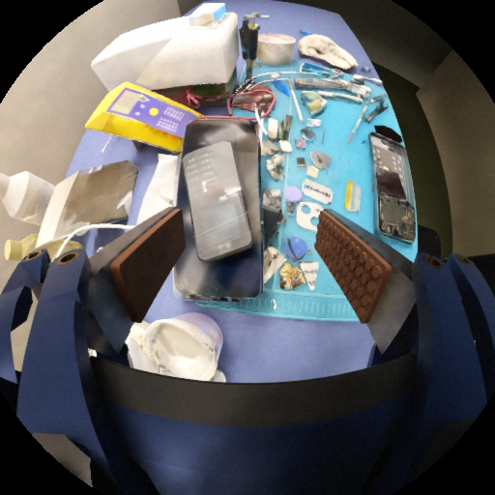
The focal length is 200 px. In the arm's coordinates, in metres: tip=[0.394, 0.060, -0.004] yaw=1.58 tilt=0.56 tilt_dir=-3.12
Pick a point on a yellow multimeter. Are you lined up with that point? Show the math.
Yellow multimeter: at (152, 115)
Spot straight below the gripper: (249, 239)
Gap right in the picture ~ -0.119 m
Gap up in the picture ~ 0.156 m
Picture right, in the arm's axes = (cos(yaw), sin(yaw)) = (cos(1.58), sin(1.58)) = (-0.009, 1.000)
Picture up, in the arm's axes = (-sin(yaw), cos(yaw)) = (-1.000, -0.009)
Move = gap right * picture right + gap up * picture up = -0.119 * (-0.009, 1.000) + 0.156 * (-1.000, -0.009) = (-0.155, -0.120) m
Target = tip + move = (0.394, 0.060) + (-0.155, -0.120) = (0.239, -0.060) m
Distance to move = sqrt((-0.155)**2 + (-0.120)**2) = 0.196 m
Lined up (within 0.02 m)? 0.196 >= 0.02, so no
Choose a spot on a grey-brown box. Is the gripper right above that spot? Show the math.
Grey-brown box: at (81, 208)
Spot straight below the gripper: (249, 239)
Gap right in the picture ~ -0.179 m
Gap up in the picture ~ 0.035 m
Picture right, in the arm's axes = (cos(yaw), sin(yaw)) = (cos(1.58), sin(1.58)) = (-0.009, 1.000)
Picture up, in the arm's axes = (-sin(yaw), cos(yaw)) = (-1.000, -0.009)
Move = gap right * picture right + gap up * picture up = -0.179 * (-0.009, 1.000) + 0.035 * (-1.000, -0.009) = (-0.033, -0.179) m
Target = tip + move = (0.394, 0.060) + (-0.033, -0.179) = (0.361, -0.119) m
Distance to move = sqrt((-0.033)**2 + (-0.179)**2) = 0.182 m
Lined up (within 0.02 m)? 0.182 >= 0.02, so no
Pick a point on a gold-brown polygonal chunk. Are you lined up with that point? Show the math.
Gold-brown polygonal chunk: at (286, 276)
Spot straight below the gripper: (249, 239)
Gap right in the picture ~ 0.043 m
Gap up in the picture ~ -0.031 m
Picture right, in the arm's axes = (cos(yaw), sin(yaw)) = (cos(1.58), sin(1.58)) = (-0.009, 1.000)
Picture up, in the arm's axes = (-sin(yaw), cos(yaw)) = (-1.000, -0.009)
Move = gap right * picture right + gap up * picture up = 0.043 * (-0.009, 1.000) + (-0.031) * (-1.000, -0.009) = (0.031, 0.043) m
Target = tip + move = (0.394, 0.060) + (0.031, 0.043) = (0.425, 0.103) m
Distance to move = sqrt(0.031**2 + 0.043**2) = 0.053 m
Lined up (within 0.02 m)? 0.053 >= 0.02, so no
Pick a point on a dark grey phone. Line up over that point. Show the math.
Dark grey phone: at (211, 193)
Spot straight below the gripper: (249, 239)
Gap right in the picture ~ -0.031 m
Gap up in the picture ~ 0.037 m
Picture right, in the arm's axes = (cos(yaw), sin(yaw)) = (cos(1.58), sin(1.58)) = (-0.009, 1.000)
Picture up, in the arm's axes = (-sin(yaw), cos(yaw)) = (-1.000, -0.009)
Move = gap right * picture right + gap up * picture up = -0.031 * (-0.009, 1.000) + 0.037 * (-1.000, -0.009) = (-0.037, -0.031) m
Target = tip + move = (0.394, 0.060) + (-0.037, -0.031) = (0.357, 0.029) m
Distance to move = sqrt((-0.037)**2 + (-0.031)**2) = 0.048 m
Lined up already (within 0.02 m)? 0.048 >= 0.02, so no
